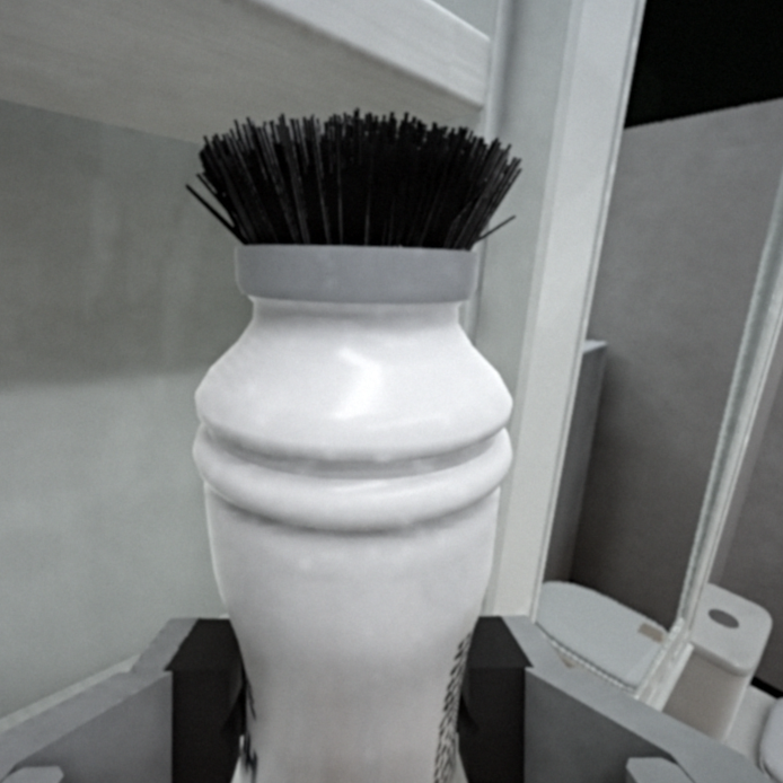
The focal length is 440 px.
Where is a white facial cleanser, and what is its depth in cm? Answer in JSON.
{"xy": [305, 451], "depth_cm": 3.9}
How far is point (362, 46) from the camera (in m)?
0.084
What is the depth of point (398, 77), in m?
0.092
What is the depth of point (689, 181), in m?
0.192
